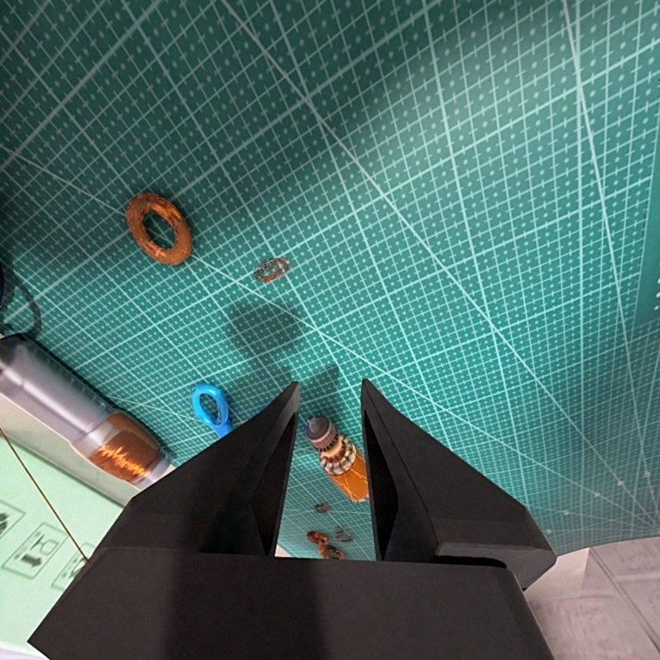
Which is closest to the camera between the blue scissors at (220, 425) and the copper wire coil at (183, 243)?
The copper wire coil.
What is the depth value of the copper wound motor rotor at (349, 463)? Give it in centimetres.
Approx. 17.6 cm.
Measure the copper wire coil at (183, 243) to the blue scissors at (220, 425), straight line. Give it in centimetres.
Approx. 14.6 cm.
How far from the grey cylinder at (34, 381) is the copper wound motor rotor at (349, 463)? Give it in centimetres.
Approx. 23.2 cm.
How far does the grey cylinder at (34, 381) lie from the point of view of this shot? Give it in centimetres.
Approx. 16.1 cm.
